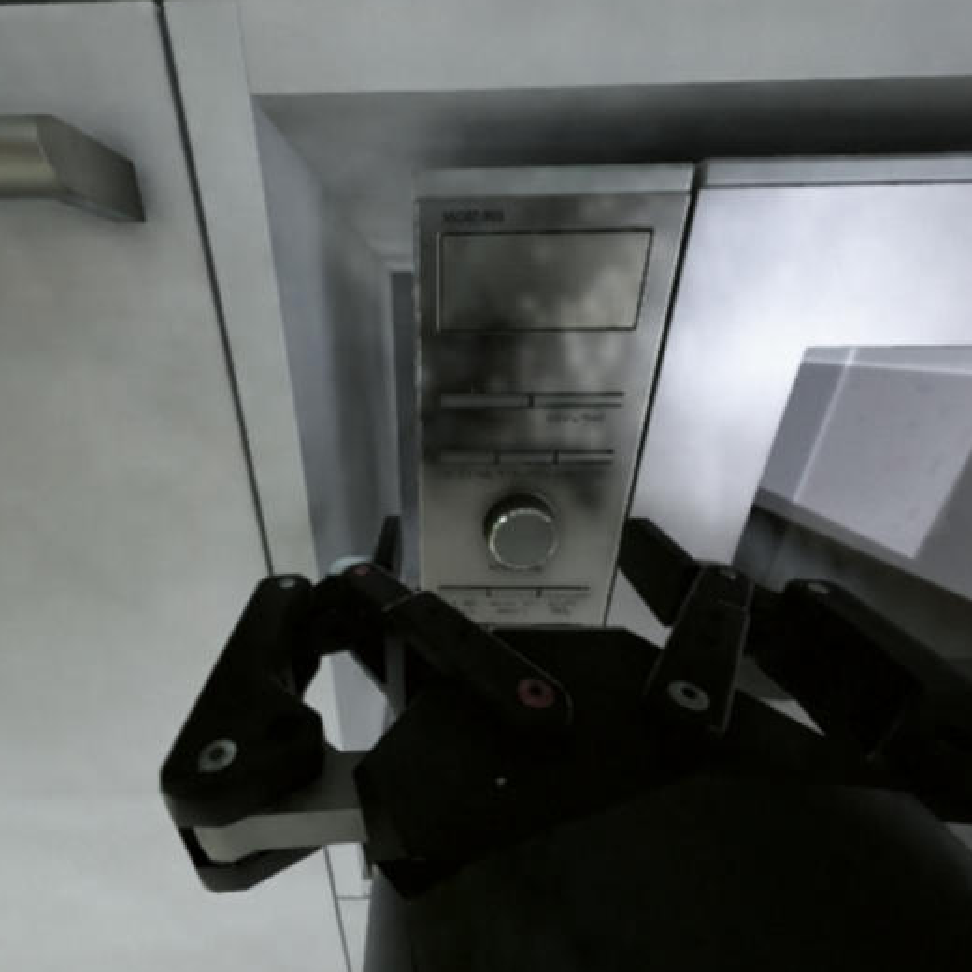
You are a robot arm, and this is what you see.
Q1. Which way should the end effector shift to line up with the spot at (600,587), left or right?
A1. Right.

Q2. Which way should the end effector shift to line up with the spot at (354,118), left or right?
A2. Left.

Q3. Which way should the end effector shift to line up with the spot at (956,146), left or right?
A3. Right.

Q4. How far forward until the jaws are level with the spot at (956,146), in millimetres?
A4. 46 millimetres.

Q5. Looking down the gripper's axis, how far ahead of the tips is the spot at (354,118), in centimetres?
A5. 1.4 centimetres.

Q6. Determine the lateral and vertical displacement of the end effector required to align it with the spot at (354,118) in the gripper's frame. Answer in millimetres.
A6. Left 54 millimetres / up 126 millimetres.

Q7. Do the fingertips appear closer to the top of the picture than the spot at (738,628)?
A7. Yes.

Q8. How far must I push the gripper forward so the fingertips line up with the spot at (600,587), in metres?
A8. 0.009 metres.

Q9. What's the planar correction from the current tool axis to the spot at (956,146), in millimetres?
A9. Right 156 millimetres / up 129 millimetres.

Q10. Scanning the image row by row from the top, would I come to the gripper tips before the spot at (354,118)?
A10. No.

